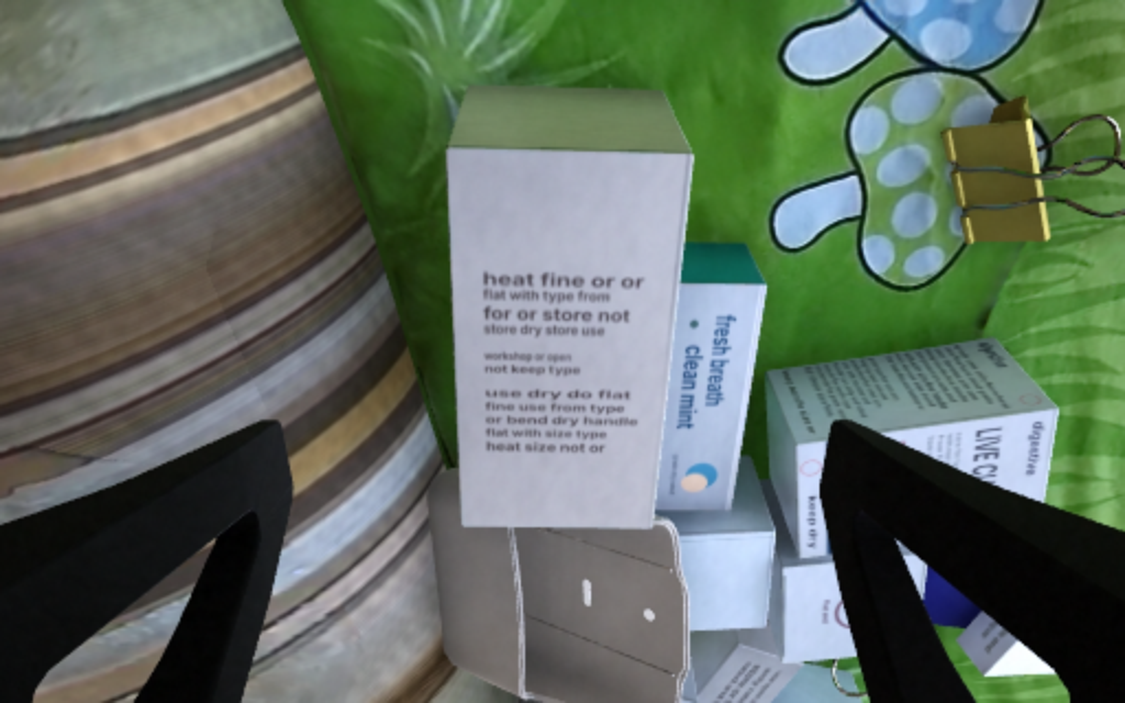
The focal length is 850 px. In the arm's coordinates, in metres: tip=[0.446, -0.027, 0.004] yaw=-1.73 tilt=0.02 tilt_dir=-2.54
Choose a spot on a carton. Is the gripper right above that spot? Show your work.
Carton: pixel (532, 181)
Spot straight below the gripper: (554, 291)
Offset right in the image ≈ -0.004 m
Offset up in the image ≈ 0.025 m
Image right, in the arm's axes = (cos(yaw), sin(yaw)) = (cos(-1.73), sin(-1.73)) = (-0.159, -0.987)
Image up, in the arm's axes = (-sin(yaw), cos(yaw)) = (0.987, -0.159)
Move = offset right × image right + offset up × image up = -0.004 × (-0.159, -0.987) + 0.025 × (0.987, -0.159) = (0.025, 0.000) m
New position = tip + move = (0.446, -0.027) + (0.025, 0.000) = (0.471, -0.027) m
Distance to move = √(0.025² + 0.000²) = 0.025 m
Lined up (within 0.02 m)? 0.025 ≥ 0.02, so no
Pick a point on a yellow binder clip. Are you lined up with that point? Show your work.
Yellow binder clip: pixel (981, 154)
Spot straight below the gripper: (554, 291)
Offset right in the image ≈ 0.106 m
Offset up in the image ≈ 0.015 m
Image right, in the arm's axes = (cos(yaw), sin(yaw)) = (cos(-1.73), sin(-1.73)) = (-0.159, -0.987)
Image up, in the arm's axes = (-sin(yaw), cos(yaw)) = (0.987, -0.159)
Move = offset right × image right + offset up × image up = 0.106 × (-0.159, -0.987) + 0.015 × (0.987, -0.159) = (-0.002, -0.107) m
New position = tip + move = (0.446, -0.027) + (-0.002, -0.107) = (0.444, -0.134) m
Distance to move = √((-0.002)² + (-0.107)²) = 0.107 m
Lined up (within 0.02 m)? 0.107 ≥ 0.02, so no
